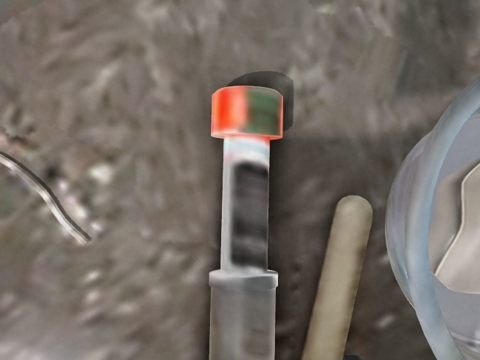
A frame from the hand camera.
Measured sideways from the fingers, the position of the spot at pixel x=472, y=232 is 2 inches to the right.
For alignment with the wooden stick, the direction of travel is right.
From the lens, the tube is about 5 inches away.
